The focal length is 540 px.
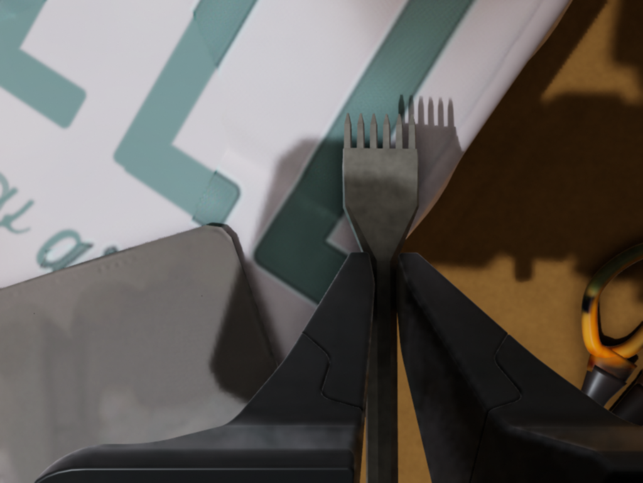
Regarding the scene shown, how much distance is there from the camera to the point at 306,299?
0.148 m

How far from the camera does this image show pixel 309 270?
148 mm

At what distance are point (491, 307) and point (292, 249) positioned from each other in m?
0.113

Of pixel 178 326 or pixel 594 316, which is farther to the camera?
pixel 594 316

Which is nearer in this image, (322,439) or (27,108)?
(322,439)

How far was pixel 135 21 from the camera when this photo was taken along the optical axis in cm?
15.9

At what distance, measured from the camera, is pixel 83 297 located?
15.7 centimetres

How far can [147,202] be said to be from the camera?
15.7cm

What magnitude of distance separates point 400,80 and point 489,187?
0.097m

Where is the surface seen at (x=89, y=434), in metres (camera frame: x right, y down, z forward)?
(-0.067, 0.055, 0.156)

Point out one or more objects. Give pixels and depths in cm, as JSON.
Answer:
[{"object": "orange handled scissors", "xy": [610, 371], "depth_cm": 21.0}]

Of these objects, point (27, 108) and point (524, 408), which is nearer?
point (524, 408)

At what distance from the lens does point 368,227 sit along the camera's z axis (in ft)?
0.387

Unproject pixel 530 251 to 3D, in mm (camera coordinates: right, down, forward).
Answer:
(86, 4, 224)

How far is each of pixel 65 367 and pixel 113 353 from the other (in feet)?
0.051

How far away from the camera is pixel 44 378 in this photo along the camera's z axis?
0.159 meters

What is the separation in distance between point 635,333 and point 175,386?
17.4 cm

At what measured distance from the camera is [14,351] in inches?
6.33
